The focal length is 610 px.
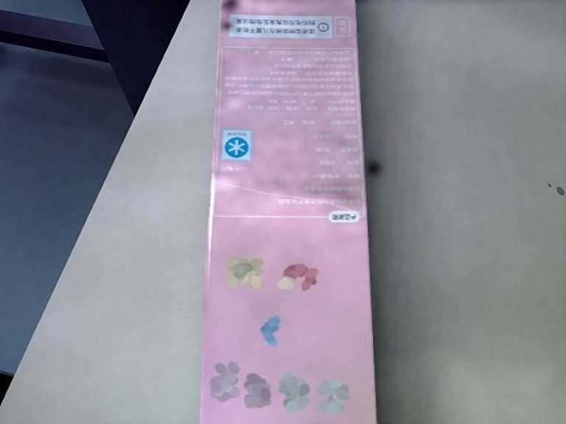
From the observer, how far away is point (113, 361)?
0.238m

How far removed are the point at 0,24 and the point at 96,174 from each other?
1.042ft

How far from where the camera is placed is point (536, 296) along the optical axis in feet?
0.803

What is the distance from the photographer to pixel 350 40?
221 mm

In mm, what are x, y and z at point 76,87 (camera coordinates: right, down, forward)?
(-404, -243, 1198)

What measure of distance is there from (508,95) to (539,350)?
116 millimetres

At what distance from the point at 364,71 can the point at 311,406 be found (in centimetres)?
16.9

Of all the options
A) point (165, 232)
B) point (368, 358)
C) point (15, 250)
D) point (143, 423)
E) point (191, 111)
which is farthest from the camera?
point (15, 250)

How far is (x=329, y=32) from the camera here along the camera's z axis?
222mm

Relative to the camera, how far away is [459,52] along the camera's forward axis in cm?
29.0

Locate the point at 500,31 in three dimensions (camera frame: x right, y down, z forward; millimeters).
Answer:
(104, -87, 294)

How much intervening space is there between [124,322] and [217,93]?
10.0 cm

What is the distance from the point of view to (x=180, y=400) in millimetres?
231

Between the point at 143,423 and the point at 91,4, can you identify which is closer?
the point at 143,423

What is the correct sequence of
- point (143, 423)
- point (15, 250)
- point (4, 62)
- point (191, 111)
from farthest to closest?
point (4, 62) → point (15, 250) → point (191, 111) → point (143, 423)

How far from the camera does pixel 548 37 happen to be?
0.959ft

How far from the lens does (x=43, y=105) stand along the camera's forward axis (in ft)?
3.882

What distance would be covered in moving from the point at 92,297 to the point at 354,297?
0.385ft

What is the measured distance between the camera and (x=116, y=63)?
2.366 ft

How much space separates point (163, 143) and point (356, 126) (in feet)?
0.338

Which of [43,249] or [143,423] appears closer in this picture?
[143,423]

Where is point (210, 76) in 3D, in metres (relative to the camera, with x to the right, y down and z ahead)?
(-0.034, -0.063, 0.287)

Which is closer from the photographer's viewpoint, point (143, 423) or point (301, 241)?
point (301, 241)
